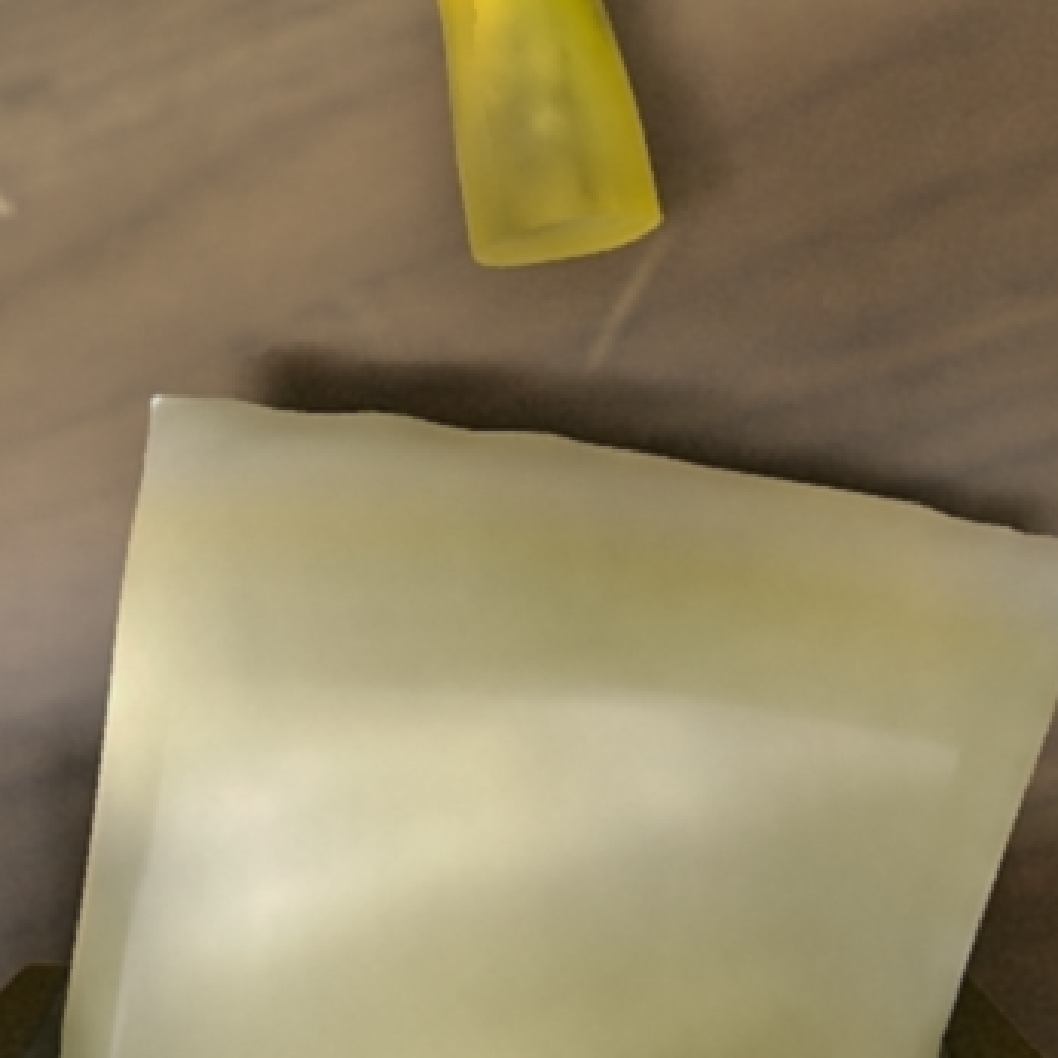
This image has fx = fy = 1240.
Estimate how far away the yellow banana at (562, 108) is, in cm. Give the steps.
Physical size ≈ 1.3 cm
Edge pixels: (452, 126), (632, 98)
Size in pixels = √((632 - 452)² + (126 - 98)²) = 182 px
Distance from the camera = focal length × physical size / size in pixels = 1240 × 1.3 / 182 = 8.9 cm
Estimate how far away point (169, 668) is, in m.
0.093
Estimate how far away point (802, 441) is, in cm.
10.9
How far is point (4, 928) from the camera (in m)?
0.128
